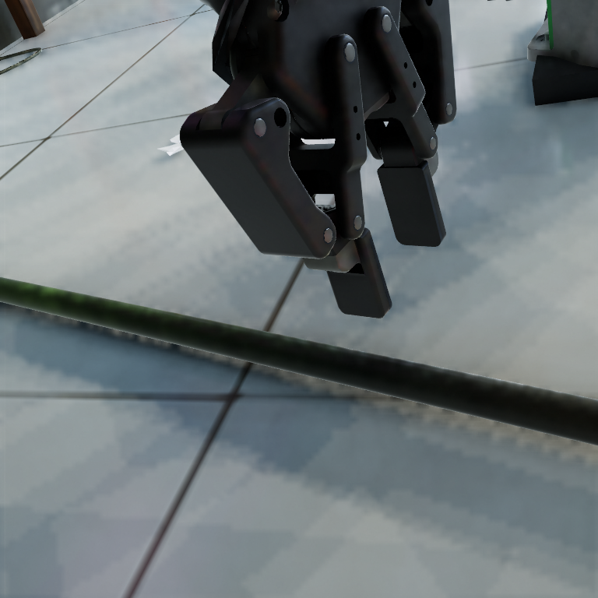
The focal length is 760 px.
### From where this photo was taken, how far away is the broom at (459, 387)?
32.5 cm

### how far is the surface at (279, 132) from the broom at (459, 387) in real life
14.8 cm

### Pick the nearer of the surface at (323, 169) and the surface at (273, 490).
The surface at (323, 169)

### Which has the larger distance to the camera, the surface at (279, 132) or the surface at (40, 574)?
The surface at (40, 574)

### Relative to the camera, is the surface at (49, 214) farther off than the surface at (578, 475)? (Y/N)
Y

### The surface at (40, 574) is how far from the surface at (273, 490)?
10.9 cm

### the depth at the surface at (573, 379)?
33.7 cm

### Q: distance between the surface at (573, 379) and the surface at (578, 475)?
5.4 cm

